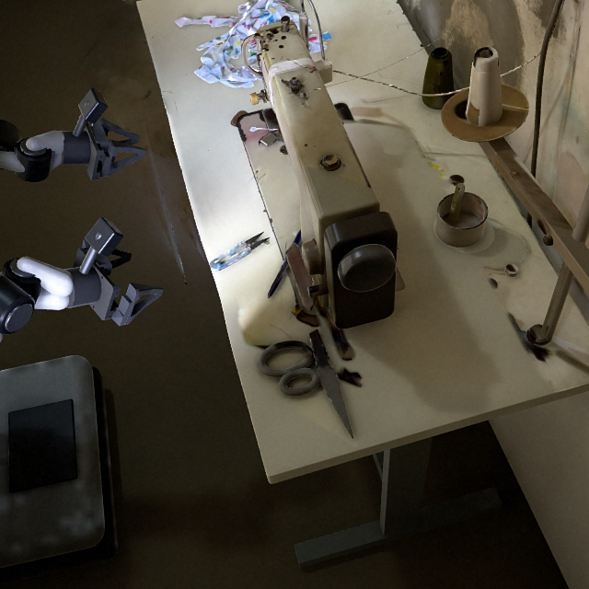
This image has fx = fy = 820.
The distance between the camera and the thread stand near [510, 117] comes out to 116 cm.
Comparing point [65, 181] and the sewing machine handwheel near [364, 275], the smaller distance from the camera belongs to the sewing machine handwheel near [364, 275].
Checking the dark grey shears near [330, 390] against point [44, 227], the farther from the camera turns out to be point [44, 227].
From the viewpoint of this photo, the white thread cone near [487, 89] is 112 cm away.
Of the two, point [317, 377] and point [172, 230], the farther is point [172, 230].
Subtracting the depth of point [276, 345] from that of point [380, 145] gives 24 cm.
